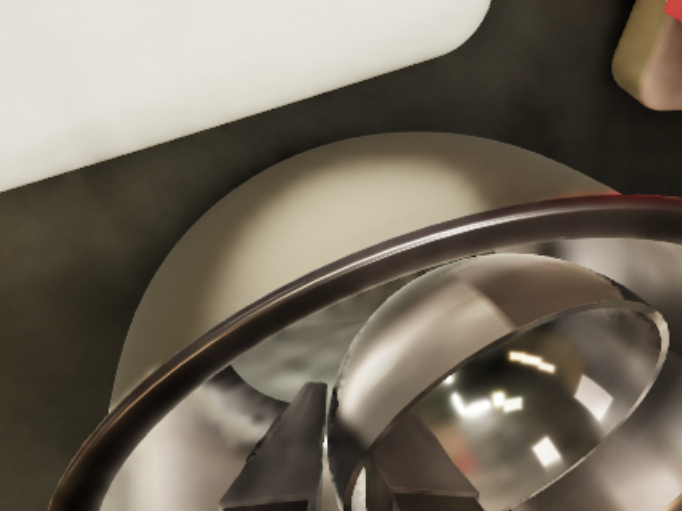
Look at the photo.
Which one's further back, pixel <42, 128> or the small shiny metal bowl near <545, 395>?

Probably the small shiny metal bowl near <545, 395>.

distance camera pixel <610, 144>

Roughly 5 in from the viewpoint.

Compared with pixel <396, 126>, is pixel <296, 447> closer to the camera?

Yes.

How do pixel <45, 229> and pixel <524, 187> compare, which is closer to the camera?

Going with pixel <524, 187>.

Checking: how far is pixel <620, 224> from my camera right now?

Looks like 3 in.

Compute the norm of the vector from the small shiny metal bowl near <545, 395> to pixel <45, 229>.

Around 4 in, point to point.

